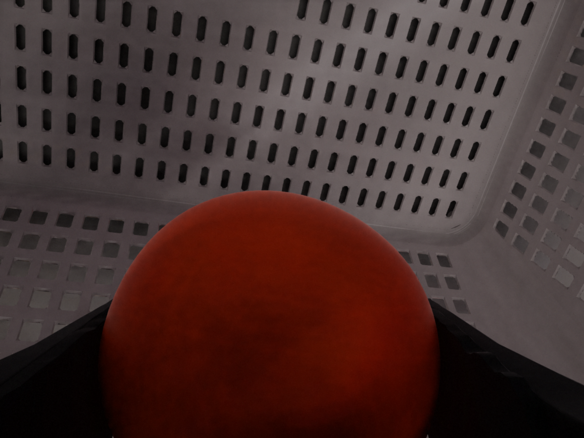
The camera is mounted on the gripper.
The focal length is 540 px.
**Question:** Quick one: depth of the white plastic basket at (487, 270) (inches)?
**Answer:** 10.4in

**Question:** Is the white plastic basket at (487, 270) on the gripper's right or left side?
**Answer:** right

